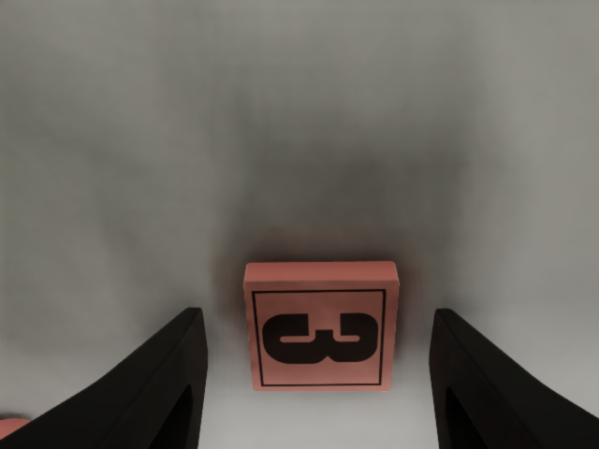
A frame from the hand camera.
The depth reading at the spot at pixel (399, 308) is 12.2 cm.
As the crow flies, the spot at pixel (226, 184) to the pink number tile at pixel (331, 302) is 3.1 cm.
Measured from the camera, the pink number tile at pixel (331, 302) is 11.3 cm away.
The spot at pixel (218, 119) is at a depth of 10.1 cm.
